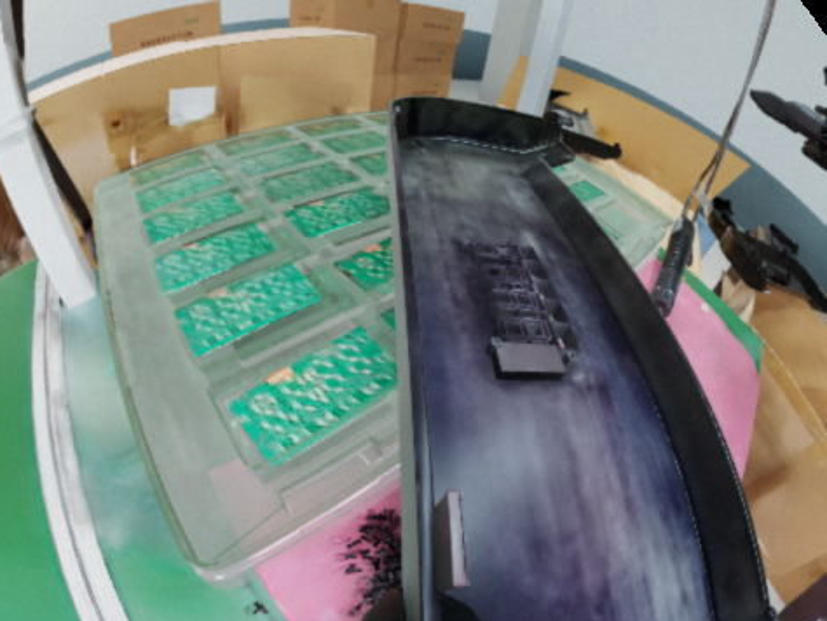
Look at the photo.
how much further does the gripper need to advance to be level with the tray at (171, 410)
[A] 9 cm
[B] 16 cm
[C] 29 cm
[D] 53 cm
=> A
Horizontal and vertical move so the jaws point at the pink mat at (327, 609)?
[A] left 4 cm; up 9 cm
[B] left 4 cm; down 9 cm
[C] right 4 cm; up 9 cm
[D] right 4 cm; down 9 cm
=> B
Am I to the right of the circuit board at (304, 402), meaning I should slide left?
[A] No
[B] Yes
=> B
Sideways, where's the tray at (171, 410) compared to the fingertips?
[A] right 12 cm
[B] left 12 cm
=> B
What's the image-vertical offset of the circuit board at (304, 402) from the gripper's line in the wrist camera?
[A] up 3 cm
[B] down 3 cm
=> A
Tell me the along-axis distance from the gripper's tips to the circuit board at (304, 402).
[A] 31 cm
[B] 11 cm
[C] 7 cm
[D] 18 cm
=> B
